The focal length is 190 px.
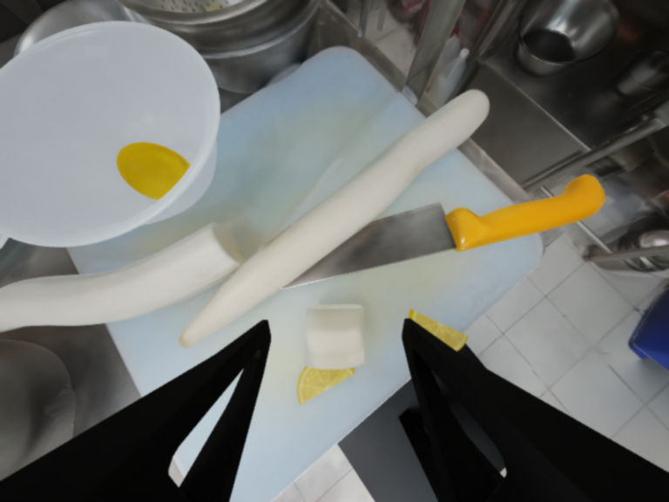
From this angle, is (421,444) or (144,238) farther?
(421,444)

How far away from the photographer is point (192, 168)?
0.446 ft

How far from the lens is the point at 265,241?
0.202 meters

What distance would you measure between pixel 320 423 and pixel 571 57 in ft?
4.765

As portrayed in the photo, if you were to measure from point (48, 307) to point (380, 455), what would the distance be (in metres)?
0.954

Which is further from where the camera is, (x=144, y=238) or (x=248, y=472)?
(x=144, y=238)

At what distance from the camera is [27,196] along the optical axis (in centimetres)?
15.1

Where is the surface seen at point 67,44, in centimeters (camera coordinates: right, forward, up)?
(-22.1, 16.1, 17.1)

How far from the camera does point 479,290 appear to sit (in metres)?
0.190

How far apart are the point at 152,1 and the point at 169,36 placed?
0.125 m

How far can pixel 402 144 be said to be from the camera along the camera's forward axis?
0.178m

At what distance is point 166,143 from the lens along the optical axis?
21.9 centimetres

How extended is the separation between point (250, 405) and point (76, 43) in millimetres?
309

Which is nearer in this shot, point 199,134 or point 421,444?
point 199,134

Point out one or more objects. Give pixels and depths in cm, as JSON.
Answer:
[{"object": "steel bowl", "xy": [564, 31], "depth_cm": 77.7}, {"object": "long white radish", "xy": [128, 293], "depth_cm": 14.9}, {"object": "large knife", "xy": [373, 245], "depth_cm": 19.1}]

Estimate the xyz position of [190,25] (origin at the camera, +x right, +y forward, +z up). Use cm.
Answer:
(-12.0, 16.2, 18.7)

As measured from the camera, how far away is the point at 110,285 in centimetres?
15.0

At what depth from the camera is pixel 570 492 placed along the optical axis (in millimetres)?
32
